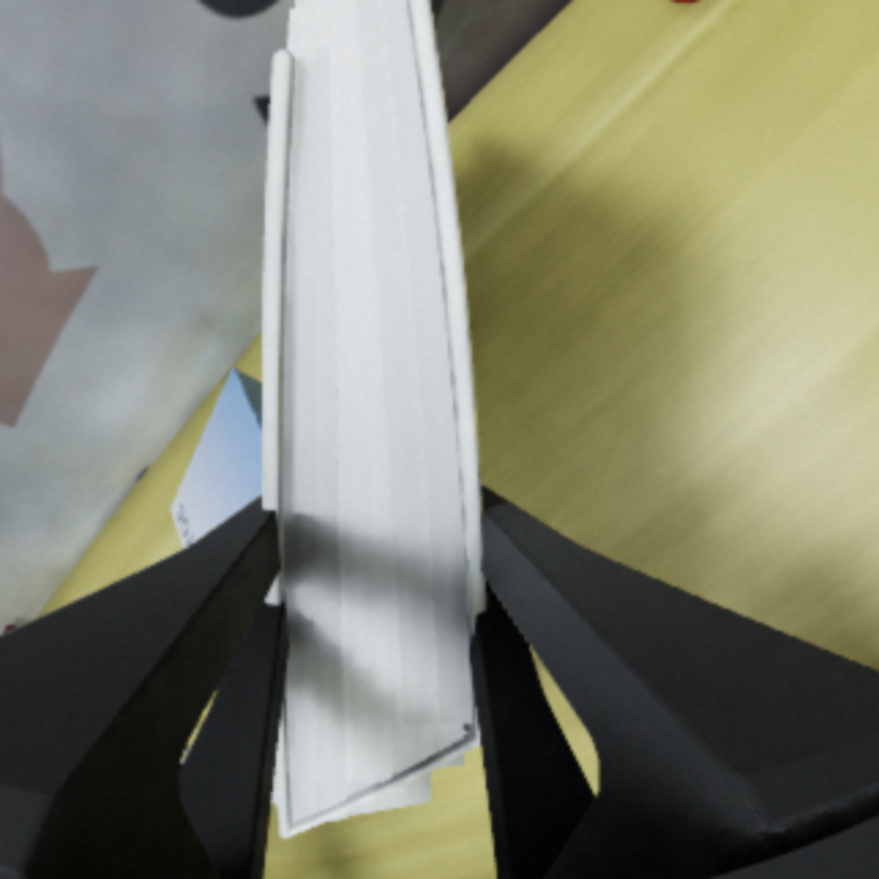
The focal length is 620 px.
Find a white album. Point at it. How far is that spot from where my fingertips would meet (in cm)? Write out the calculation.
Where the fingertips would meet: pixel (377, 518), depth ≈ 10.1 cm
White album: pixel (345, 91), depth ≈ 6.6 cm
Forward = object depth - fingertip depth = 6.6 - 10.1 = -3.5 cm
Right of the fingertips ≈ -0.4 cm
Down from the fingertips ≈ -5.6 cm
Straight-line distance = √(forward² + right² + down²) = √((-3.5)² + (-0.4)² + (-5.6)²) = 6.6 cm
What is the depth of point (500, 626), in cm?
8.4
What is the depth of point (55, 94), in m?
0.181
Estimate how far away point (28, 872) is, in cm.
2.0
